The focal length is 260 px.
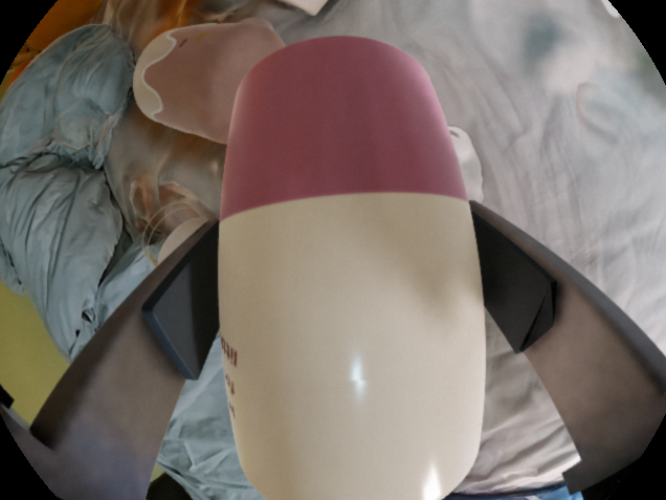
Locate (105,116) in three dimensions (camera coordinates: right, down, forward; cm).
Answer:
(-31.1, -18.2, 21.6)

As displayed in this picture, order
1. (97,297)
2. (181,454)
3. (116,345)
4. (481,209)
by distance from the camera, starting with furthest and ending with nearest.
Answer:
1. (97,297)
2. (181,454)
3. (481,209)
4. (116,345)

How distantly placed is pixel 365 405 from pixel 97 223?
1.505 feet

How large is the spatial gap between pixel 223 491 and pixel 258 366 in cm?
42.8

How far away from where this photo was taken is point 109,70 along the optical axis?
19.7cm

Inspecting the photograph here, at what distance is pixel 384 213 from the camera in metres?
0.038

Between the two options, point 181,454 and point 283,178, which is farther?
point 181,454

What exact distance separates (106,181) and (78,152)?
0.386 ft

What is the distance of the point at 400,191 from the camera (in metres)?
0.039

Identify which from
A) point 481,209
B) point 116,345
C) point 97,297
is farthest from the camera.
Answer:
point 97,297

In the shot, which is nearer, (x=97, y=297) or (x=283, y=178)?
(x=283, y=178)

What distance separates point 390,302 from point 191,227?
217 mm

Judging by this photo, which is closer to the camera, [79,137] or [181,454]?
[181,454]

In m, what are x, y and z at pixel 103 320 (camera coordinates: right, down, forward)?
(-0.344, 0.105, 0.263)

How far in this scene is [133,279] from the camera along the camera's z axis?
27.4cm

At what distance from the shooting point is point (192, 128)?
0.128m

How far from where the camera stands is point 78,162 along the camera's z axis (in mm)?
308

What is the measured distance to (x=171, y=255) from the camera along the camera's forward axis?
0.172 feet

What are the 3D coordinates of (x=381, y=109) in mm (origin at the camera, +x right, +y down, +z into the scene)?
(9, -25, 40)

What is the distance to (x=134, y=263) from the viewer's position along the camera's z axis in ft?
0.889

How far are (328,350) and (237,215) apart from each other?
0.095ft

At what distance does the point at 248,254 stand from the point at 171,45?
0.528ft

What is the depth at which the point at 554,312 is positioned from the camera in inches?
1.37
